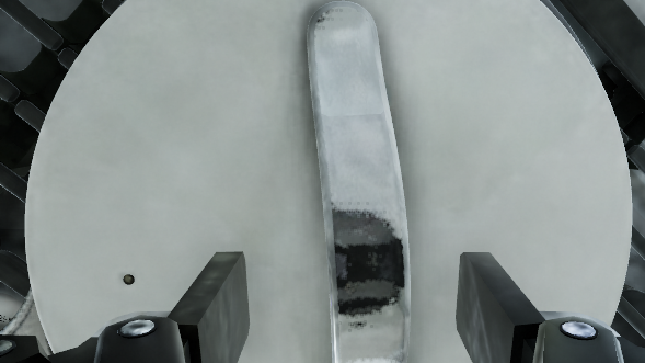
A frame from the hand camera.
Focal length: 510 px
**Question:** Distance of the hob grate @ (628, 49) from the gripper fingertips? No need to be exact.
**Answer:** 25 centimetres

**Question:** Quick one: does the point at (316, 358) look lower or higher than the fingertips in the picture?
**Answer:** lower

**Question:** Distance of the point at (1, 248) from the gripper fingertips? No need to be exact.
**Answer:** 30 centimetres

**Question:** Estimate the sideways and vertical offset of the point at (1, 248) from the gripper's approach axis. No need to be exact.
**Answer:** left 23 centimetres and down 6 centimetres

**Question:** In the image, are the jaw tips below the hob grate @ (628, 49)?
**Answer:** yes

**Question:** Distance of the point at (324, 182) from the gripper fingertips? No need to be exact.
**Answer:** 3 centimetres

